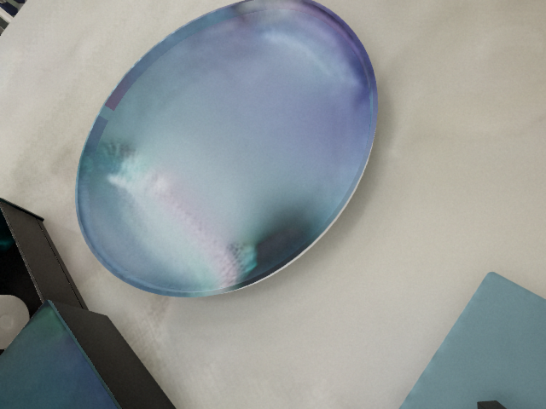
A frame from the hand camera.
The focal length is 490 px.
In camera coordinates, the blue round plate at (188, 145) has a depth of 0.406 m.
The distance from the camera to the spot at pixel (245, 80) comes out to 0.406 m.
Straight-line distance, the blue round plate at (188, 145) to the spot at pixel (335, 115): 0.127 m.
The distance from the spot at pixel (350, 81) to the spot at pixel (505, 334) is 0.200 m.
From the camera's viewpoint, the farther of the spot at pixel (350, 81) and the spot at pixel (118, 129) is the spot at pixel (118, 129).
